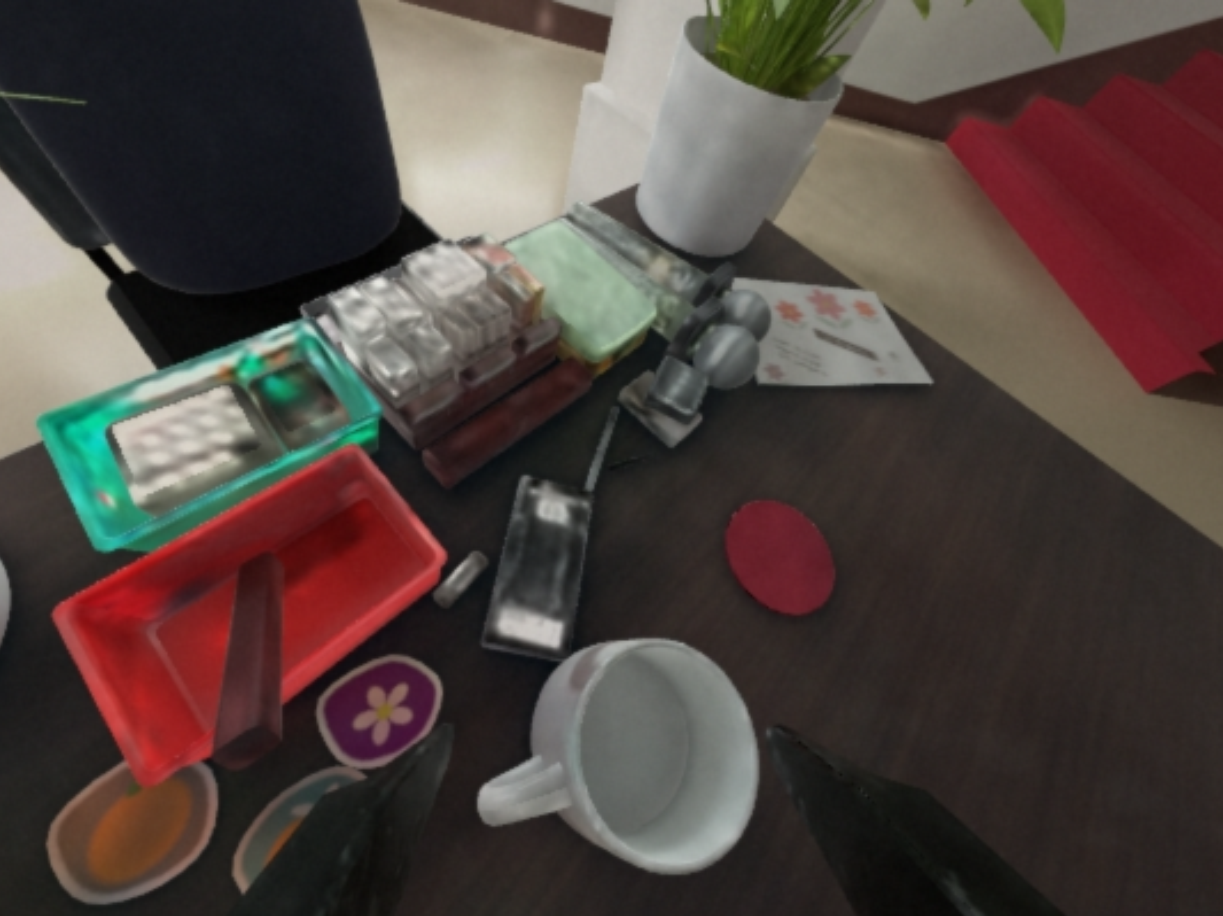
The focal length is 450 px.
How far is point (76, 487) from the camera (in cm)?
22.3
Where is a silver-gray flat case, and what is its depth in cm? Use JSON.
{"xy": [544, 513], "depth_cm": 30.3}
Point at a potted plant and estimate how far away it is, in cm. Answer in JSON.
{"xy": [705, 184], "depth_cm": 43.7}
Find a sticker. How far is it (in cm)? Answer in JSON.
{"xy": [141, 845], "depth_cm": 20.5}
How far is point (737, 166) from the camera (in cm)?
41.7
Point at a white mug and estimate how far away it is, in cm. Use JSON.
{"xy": [678, 724], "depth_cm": 26.8}
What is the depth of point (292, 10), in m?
0.479
